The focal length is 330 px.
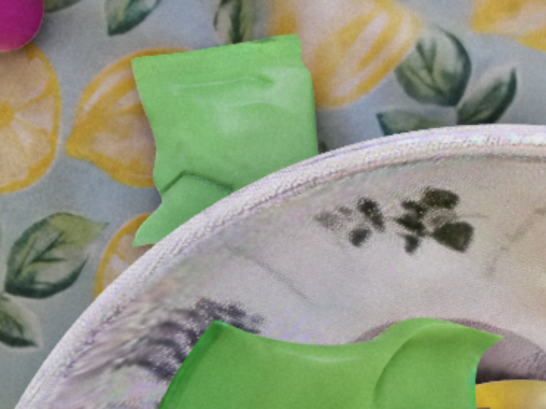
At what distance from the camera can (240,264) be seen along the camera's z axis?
0.127m

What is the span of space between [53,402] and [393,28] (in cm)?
18.4

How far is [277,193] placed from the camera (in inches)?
3.91

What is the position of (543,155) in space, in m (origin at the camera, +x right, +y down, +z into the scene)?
(0.081, -0.015, 0.081)

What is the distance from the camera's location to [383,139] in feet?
0.297

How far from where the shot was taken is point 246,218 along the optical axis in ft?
0.344

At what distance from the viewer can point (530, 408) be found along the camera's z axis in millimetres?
111

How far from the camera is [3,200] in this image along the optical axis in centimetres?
20.4

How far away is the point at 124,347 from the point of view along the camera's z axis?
0.133 m

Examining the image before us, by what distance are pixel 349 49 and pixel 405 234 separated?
0.088 m

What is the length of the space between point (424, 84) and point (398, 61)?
1.6 cm

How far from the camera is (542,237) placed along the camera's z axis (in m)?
0.111

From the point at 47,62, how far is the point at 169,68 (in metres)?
0.067

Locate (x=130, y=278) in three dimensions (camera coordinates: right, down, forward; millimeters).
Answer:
(-38, 19, 114)

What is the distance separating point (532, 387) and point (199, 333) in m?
0.126

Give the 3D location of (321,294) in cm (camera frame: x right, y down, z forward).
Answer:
(2.5, 3.5, 14.5)

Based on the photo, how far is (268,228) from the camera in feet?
0.377
